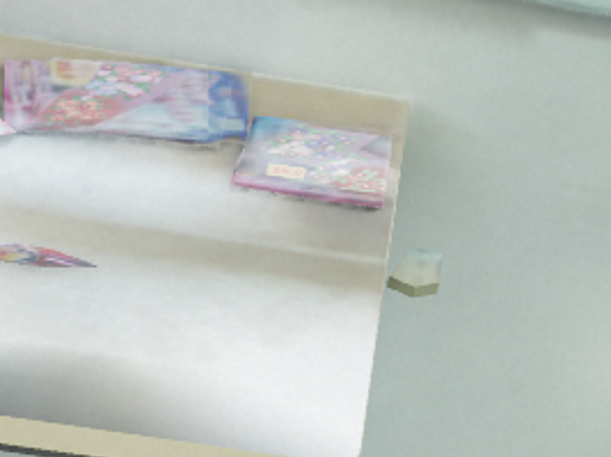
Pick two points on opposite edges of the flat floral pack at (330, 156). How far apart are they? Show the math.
Physical span ≈ 14.1 cm
Opposite edges: (245, 146), (386, 164)
Apparent span = √((386 − 245)² + (164 − 146)²) = 142 px
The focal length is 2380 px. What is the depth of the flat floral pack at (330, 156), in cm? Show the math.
Depth = focal length × physical span ÷ apparent span = 2380 × 14.1 ÷ 142 = 236.3 cm
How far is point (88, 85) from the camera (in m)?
2.398
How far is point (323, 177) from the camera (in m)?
2.326
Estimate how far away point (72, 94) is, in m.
2.375
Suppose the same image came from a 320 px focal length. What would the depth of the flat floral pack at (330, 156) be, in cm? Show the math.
Depth = focal length × physical span ÷ apparent span = 320 × 14.1 ÷ 142 = 31.8 cm
